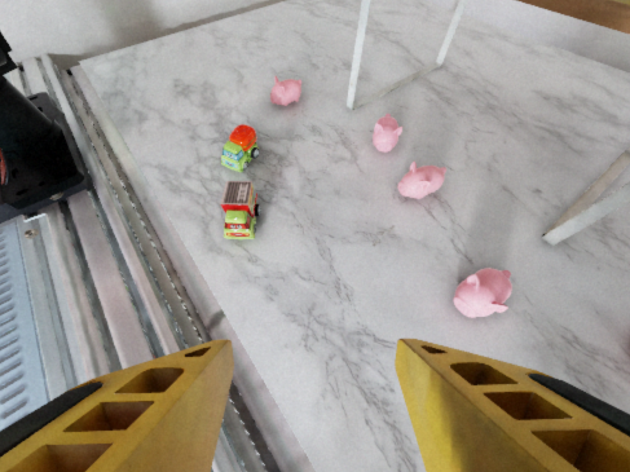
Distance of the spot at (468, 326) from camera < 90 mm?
No
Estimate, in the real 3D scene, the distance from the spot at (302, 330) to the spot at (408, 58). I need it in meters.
0.482 m
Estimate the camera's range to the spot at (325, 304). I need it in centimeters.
21.7 cm
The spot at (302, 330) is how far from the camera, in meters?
0.206 m
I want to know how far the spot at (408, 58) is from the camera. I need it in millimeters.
424 mm
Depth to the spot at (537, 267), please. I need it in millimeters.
236 mm
